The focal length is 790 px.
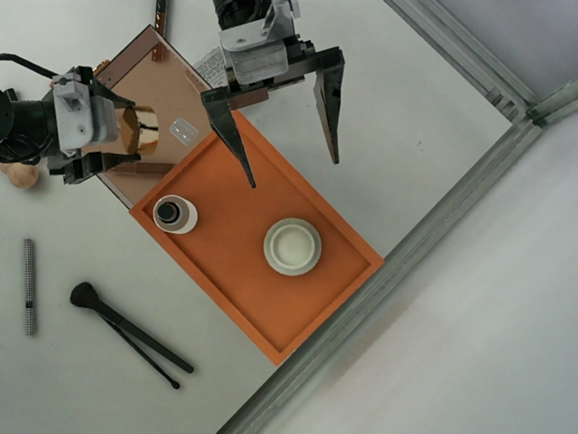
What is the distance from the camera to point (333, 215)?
0.853 m

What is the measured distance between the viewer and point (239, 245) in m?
0.856

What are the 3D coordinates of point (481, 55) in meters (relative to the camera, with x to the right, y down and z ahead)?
(0.273, -0.230, 1.123)

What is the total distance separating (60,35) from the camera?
1.091 meters

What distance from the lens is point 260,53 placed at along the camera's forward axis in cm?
62.2

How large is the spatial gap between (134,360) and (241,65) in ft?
1.883

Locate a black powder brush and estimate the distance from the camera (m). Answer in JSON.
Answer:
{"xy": [77, 298], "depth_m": 1.048}

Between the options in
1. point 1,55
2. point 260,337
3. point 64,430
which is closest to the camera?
point 1,55

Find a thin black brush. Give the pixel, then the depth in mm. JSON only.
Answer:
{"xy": [147, 358], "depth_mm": 1062}

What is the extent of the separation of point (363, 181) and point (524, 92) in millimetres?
268

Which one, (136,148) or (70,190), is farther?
(70,190)

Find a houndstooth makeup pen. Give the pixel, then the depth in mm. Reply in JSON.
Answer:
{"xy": [28, 252], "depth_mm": 1067}

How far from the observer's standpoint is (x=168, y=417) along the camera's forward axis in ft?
3.492

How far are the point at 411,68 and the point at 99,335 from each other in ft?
1.837

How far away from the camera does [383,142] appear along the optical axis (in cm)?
107.9

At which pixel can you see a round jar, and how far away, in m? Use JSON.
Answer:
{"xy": [300, 247], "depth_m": 0.817}

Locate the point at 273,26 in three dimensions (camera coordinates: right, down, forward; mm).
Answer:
(-12, -149, 618)

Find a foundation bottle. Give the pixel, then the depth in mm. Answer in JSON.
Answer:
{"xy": [171, 215], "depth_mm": 759}

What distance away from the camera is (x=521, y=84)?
112.0 centimetres

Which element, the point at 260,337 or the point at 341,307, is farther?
the point at 341,307

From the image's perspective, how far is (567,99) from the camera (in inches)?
39.58

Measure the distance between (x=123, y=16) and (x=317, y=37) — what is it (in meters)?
0.269
